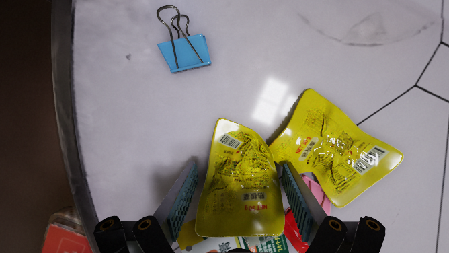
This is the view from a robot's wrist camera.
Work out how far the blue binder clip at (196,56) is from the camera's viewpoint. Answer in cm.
It's about 14.2 centimetres away.
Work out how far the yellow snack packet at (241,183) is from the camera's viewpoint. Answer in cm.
It's about 14.9 centimetres away.
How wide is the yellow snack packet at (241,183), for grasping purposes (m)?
That'd be about 0.072 metres.
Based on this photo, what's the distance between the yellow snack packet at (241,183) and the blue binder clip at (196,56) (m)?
That's roughly 0.128 metres.
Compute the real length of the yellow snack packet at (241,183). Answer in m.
0.106 metres end to end.
